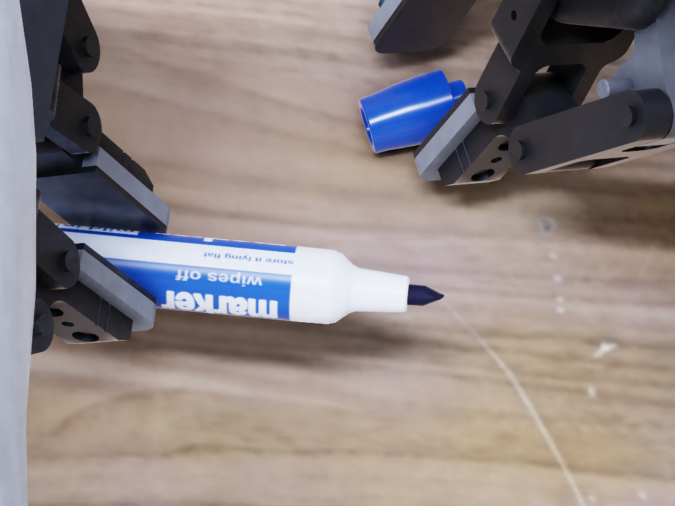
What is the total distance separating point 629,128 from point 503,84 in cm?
5.4

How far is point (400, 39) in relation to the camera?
71.3 centimetres

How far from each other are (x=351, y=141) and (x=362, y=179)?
0.038 feet

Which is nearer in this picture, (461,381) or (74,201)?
(74,201)

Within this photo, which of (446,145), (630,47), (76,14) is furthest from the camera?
(630,47)

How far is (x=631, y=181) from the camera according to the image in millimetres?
719

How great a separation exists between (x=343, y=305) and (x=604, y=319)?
3.75 inches

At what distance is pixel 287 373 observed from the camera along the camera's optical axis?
2.293 feet

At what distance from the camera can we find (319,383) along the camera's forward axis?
698 millimetres

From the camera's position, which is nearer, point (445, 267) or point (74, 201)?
point (74, 201)

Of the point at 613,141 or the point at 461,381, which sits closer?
the point at 613,141

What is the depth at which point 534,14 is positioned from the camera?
633 mm

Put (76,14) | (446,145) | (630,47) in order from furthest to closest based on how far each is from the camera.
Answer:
(630,47)
(446,145)
(76,14)

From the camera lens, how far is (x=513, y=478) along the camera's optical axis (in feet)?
2.253

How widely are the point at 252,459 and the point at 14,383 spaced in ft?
2.004

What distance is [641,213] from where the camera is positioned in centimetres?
71.6

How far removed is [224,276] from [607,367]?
11.8 cm

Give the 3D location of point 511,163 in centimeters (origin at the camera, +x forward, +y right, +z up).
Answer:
(69.0, 4.5, 2.3)

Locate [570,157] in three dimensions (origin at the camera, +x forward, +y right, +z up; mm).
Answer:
(633, 55, 23)

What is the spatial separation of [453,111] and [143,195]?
0.294 feet

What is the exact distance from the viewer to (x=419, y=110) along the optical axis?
0.710m

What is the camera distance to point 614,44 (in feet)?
2.149

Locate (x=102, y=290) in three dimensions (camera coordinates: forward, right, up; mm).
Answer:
(621, -55, -9)
